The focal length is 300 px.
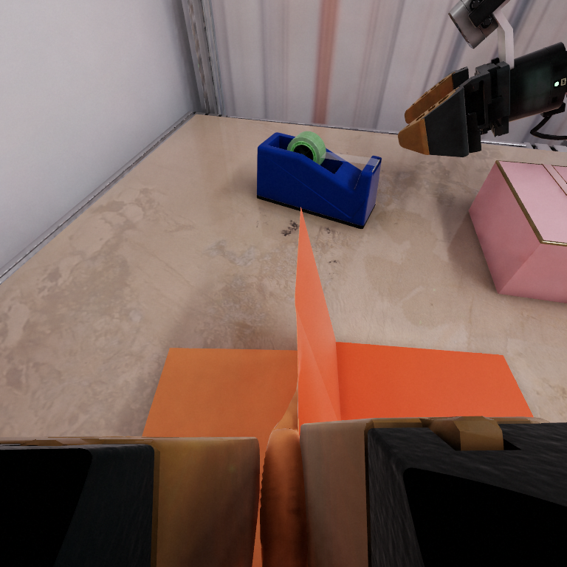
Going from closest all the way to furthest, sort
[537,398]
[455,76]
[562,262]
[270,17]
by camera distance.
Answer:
[537,398] < [562,262] < [455,76] < [270,17]

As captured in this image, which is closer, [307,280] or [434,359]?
[307,280]

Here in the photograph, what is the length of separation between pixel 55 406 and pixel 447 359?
31.1 centimetres

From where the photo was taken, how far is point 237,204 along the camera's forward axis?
15.86 inches

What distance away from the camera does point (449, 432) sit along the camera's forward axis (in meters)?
0.017

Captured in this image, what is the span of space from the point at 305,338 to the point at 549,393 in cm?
23.6

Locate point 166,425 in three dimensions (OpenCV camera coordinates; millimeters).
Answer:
(-84, 103, 217)

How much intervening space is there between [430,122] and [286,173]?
0.158m

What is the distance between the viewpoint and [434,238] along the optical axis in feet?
1.174

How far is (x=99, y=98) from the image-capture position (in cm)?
44.2

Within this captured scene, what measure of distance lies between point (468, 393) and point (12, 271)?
1.560ft

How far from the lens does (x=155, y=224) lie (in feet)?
1.224

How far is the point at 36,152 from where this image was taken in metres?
0.373

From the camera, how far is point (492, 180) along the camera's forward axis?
34.2 centimetres

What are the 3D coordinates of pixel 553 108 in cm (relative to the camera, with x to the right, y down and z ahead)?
(26.8, -17.3, 29.9)

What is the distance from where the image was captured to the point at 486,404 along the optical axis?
0.225 metres

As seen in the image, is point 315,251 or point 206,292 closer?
point 206,292
